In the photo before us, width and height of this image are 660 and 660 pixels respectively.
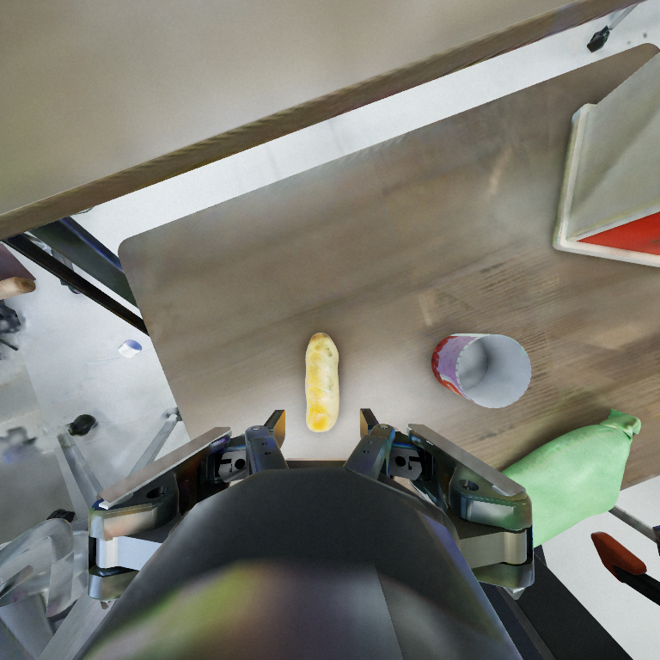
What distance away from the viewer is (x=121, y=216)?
36.93 inches

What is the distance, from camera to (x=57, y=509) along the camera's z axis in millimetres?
942

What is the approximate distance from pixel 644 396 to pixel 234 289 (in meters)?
0.463

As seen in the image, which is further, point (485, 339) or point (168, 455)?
point (485, 339)

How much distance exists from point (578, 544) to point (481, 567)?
1.586 metres

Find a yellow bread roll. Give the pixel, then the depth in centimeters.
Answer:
(323, 345), 23.1 centimeters

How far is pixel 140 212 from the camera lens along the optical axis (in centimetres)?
93.9

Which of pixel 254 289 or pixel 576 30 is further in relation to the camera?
pixel 576 30

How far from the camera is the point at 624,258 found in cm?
24.9

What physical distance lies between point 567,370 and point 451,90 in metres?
1.264

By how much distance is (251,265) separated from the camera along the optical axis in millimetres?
253

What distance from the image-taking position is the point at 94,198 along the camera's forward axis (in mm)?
134

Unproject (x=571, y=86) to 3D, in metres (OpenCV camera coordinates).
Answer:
(0.261, -0.264, 0.255)

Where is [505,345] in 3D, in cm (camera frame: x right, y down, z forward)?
(16.4, 1.5, 22.0)

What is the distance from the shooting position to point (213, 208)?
25.2cm

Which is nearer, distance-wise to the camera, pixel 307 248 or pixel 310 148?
pixel 307 248

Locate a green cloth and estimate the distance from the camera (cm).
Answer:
(592, 473), 22.2 cm

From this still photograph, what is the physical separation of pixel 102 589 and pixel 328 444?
0.202 m

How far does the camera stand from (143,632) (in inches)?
0.95
